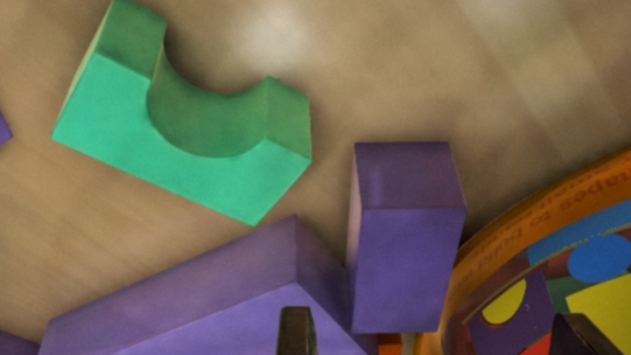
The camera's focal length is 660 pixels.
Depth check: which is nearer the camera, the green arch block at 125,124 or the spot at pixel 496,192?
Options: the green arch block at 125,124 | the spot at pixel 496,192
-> the green arch block at 125,124
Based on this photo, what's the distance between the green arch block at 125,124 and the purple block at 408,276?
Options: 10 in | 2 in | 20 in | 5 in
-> 5 in
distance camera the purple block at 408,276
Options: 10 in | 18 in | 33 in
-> 10 in
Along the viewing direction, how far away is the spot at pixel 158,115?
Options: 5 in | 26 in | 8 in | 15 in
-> 8 in
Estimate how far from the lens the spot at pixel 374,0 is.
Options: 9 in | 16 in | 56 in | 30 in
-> 9 in
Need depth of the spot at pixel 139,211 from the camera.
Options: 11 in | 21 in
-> 11 in
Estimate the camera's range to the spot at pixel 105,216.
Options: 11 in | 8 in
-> 11 in
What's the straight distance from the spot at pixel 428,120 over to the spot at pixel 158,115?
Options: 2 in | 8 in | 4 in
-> 4 in
